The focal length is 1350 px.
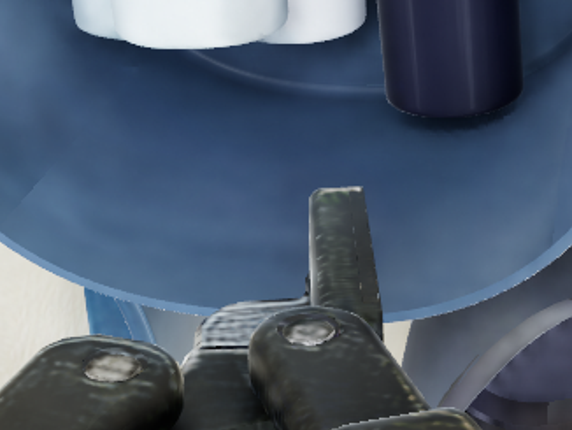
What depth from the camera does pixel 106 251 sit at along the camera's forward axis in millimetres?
252

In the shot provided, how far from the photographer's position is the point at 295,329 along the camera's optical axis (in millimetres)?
124

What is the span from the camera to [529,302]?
0.858ft

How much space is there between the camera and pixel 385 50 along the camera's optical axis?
28.4cm

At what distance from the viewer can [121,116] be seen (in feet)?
0.948

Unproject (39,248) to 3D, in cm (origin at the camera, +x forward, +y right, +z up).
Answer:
(24.7, -4.5, -0.6)

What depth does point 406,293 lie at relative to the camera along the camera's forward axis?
23.5 centimetres

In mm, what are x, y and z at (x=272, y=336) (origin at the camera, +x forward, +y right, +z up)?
(123, -1, -11)

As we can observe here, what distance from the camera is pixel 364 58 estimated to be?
309 mm

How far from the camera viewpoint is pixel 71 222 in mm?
256

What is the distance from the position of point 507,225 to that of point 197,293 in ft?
0.187

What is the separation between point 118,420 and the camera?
0.368ft

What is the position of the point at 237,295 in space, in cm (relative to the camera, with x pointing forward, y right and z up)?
(24.4, -0.9, -1.5)

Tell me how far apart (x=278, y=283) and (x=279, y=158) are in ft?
0.161
